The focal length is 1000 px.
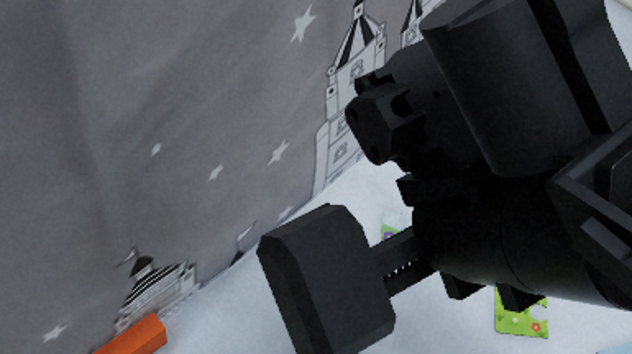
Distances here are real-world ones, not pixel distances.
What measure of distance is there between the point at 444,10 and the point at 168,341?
44.5 centimetres

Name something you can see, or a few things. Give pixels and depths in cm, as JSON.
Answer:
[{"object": "small orange block", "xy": [140, 348], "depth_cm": 70.1}]

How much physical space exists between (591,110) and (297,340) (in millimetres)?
170

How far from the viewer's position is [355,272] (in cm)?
42.1

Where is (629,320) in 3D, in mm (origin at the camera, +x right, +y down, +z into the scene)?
(243, 111, 773)

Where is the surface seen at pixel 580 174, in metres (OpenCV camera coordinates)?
(0.084, -0.001, 0.318)

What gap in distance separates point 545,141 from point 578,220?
3.2 centimetres

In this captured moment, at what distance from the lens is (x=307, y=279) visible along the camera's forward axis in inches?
16.20

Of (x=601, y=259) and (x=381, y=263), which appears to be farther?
(x=381, y=263)

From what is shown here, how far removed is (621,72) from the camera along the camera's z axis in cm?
32.7

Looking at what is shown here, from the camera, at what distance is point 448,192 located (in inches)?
16.09

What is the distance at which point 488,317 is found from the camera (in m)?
0.764

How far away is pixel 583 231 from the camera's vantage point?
12.10 inches

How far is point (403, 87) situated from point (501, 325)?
1.318ft

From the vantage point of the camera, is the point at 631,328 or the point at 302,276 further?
the point at 631,328

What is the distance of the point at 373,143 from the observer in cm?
41.0

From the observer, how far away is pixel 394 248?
0.436 metres

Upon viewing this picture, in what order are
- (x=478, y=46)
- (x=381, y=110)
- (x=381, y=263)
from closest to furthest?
1. (x=478, y=46)
2. (x=381, y=110)
3. (x=381, y=263)
